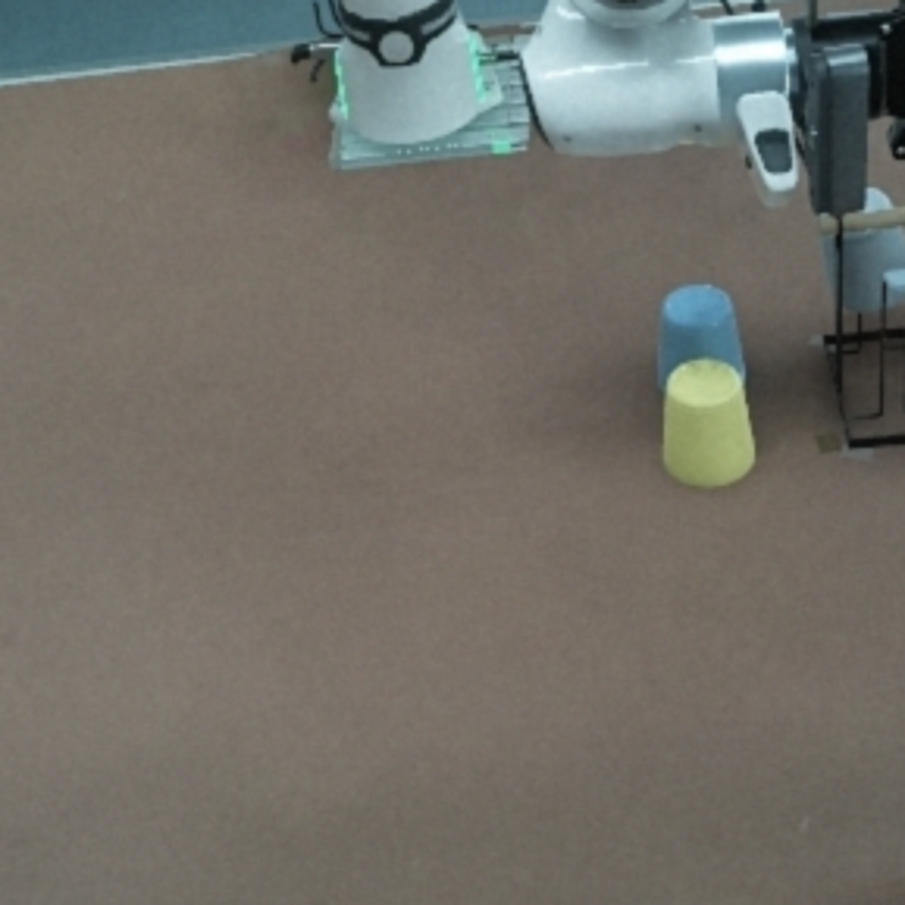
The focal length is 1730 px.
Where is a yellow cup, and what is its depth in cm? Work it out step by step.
Position in the image: (696, 433)
Opposite edges: (709, 360), (709, 488)
Size in the image = 488 − 360 = 128 px
Real size ≈ 10.2 cm
Distance = focal length × real size / size in the image = 1730 × 10.2 / 128 = 137.9 cm
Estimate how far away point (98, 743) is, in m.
1.268
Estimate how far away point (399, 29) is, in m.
1.738
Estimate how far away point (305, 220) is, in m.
1.763
